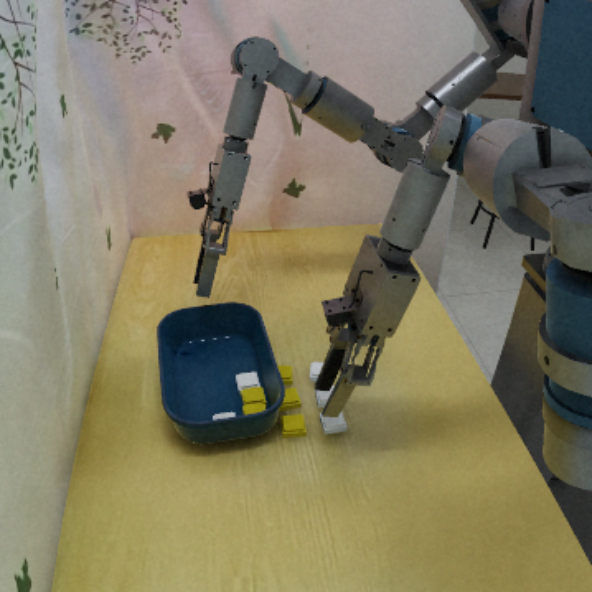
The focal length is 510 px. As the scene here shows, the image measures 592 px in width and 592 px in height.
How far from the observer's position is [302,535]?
1.793 feet

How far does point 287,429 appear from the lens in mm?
660

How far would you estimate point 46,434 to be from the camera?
1.660 ft

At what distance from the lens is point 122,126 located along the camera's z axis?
875mm

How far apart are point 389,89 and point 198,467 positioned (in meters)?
0.819

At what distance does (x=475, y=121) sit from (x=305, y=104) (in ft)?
1.168

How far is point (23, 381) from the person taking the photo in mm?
442

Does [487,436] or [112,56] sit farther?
[112,56]

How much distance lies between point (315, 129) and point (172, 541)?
82.4 centimetres

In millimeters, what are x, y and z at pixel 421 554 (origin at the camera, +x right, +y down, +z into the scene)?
(138, 300, 519)

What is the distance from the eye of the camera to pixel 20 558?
15.41 inches

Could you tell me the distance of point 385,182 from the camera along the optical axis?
112.2cm

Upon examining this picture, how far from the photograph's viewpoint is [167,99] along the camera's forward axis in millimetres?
883

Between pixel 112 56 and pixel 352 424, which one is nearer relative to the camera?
pixel 352 424

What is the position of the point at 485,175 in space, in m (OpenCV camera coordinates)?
(0.121, -0.075, 0.301)

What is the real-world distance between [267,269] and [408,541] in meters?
0.606

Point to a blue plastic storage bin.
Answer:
[190,361]

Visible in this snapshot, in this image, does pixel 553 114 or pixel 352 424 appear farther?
pixel 352 424
